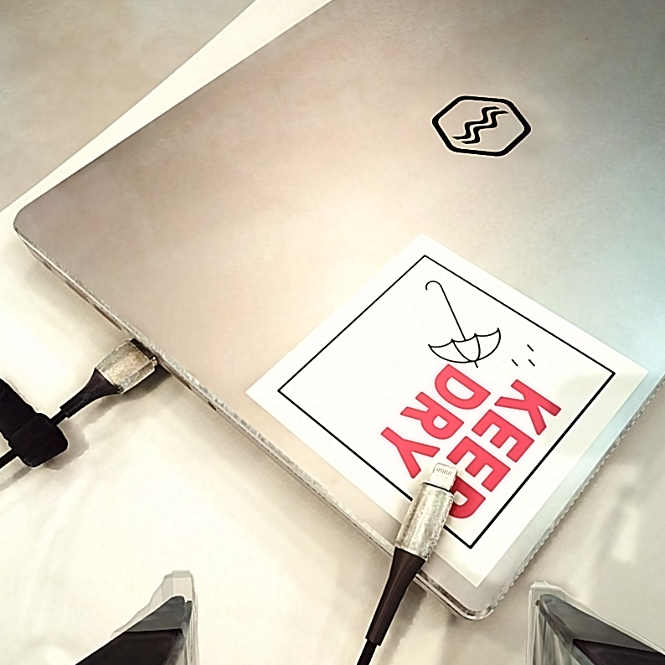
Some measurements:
1. Is the charging plug at (425, 535) more than 40 cm from where the picture was taken?
No
2. Which is more close to camera, the silver laptop at (508, 215) or point (398, 560)?
Point (398, 560)
3. Depth to point (185, 548), please.
21.6 cm
4. does the camera sit more than 40 cm from point (69, 445)
No
5. Say the depth of point (67, 185).
28.1 cm
6. The silver laptop at (508, 215) to point (636, 199), how far?
4.8 cm
7. Tell me the distance from the viewpoint to point (636, 199).
26.3 cm
